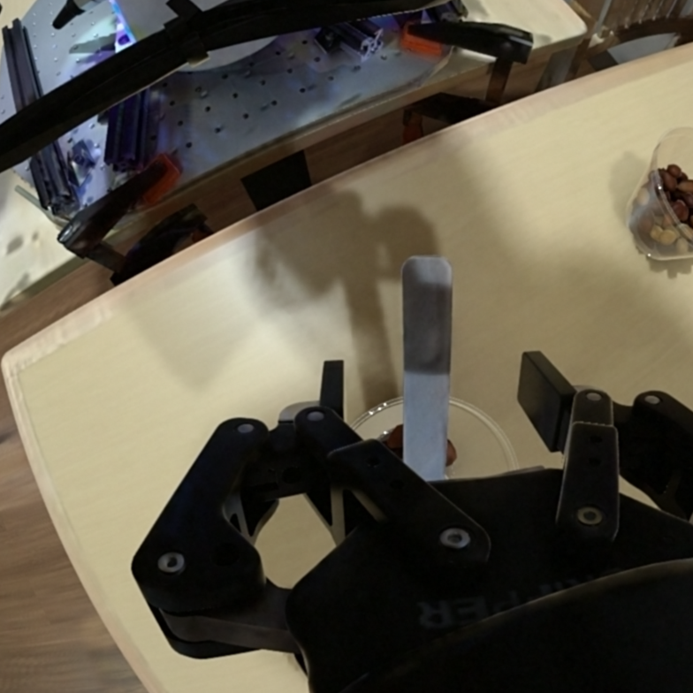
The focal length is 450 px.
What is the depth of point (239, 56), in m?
0.31
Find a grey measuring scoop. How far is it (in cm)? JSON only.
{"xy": [419, 389], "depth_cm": 18.3}
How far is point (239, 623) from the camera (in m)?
0.06
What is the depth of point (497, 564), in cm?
6.7
